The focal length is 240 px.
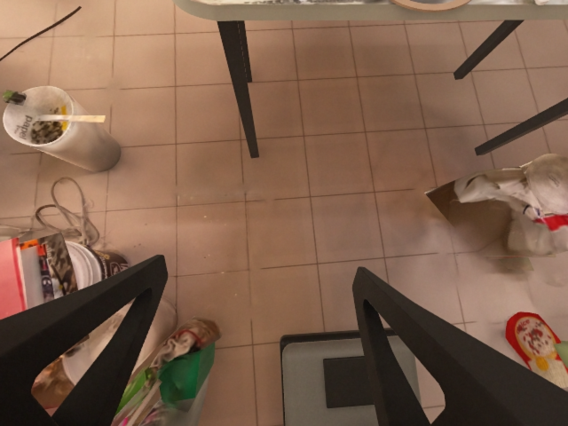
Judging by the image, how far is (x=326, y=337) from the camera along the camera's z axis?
0.929 m

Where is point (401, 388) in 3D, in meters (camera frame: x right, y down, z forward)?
(0.042, 0.063, 0.088)

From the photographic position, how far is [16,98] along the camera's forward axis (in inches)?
32.89

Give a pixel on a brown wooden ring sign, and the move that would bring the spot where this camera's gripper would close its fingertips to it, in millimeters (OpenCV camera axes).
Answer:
(421, 6), offset (190, -297, 202)

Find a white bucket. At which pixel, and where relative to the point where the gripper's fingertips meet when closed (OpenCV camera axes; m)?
(90, 143), offset (-0.734, -0.295, 0.816)

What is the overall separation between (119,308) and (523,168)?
4.179 ft

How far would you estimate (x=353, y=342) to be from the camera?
0.870 meters

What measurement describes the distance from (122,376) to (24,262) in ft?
2.870

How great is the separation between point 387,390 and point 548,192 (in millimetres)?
1178

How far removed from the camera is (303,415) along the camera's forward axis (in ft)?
2.620

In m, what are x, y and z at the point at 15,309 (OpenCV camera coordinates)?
(-0.682, 0.244, 0.617)

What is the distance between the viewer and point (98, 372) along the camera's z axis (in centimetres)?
8.4

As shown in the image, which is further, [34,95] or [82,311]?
[34,95]

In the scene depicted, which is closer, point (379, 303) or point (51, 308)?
point (51, 308)

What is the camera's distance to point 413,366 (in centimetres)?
83.9

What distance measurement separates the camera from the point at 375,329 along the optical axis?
100 millimetres

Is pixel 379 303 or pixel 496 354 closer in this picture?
pixel 496 354

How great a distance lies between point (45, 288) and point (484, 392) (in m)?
0.935

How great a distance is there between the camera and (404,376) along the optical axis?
0.090 meters
